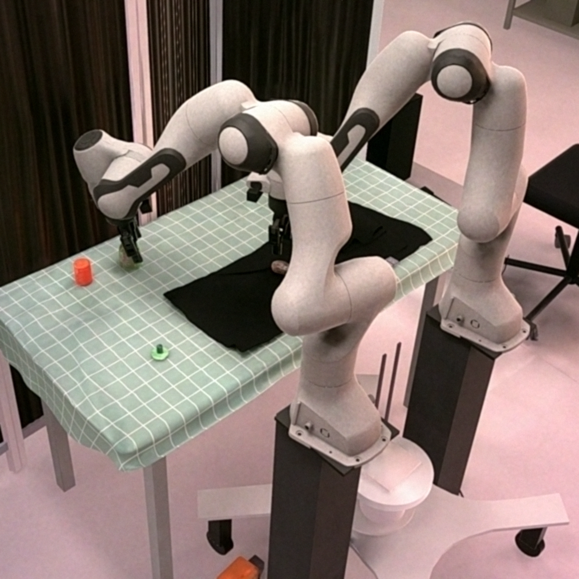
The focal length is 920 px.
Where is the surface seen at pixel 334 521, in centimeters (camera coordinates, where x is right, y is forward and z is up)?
(10.5, 210.9, -53.4)

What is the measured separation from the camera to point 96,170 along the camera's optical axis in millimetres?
1952

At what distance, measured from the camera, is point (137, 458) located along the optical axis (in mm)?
1878

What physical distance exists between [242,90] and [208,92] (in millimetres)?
66

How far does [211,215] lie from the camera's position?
2.478 meters

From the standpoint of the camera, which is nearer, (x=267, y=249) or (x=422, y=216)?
(x=267, y=249)

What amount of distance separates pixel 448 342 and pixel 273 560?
693mm

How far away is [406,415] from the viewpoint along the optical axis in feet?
8.087

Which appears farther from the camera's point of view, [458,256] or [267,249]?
[267,249]

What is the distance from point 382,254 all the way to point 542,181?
3.345 ft

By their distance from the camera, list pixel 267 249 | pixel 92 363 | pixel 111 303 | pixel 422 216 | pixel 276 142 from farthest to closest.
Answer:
pixel 422 216
pixel 267 249
pixel 111 303
pixel 92 363
pixel 276 142

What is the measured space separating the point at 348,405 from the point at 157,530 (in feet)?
2.163

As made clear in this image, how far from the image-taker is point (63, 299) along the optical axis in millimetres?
2190

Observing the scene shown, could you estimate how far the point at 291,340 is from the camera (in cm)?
211.6

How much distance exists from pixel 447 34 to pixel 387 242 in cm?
69.4

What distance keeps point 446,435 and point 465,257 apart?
54.5 centimetres

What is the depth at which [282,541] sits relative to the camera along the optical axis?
2.195 m

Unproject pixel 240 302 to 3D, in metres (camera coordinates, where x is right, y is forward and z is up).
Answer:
(-0.117, 2.203, -0.032)

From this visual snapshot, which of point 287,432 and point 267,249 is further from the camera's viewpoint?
point 267,249

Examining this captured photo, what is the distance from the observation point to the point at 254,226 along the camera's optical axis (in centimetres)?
245.1

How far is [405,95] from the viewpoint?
187.7 centimetres

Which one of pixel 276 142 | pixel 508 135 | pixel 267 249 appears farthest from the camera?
pixel 267 249

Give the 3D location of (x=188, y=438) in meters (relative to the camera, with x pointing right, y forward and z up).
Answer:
(-0.212, 1.933, -0.315)
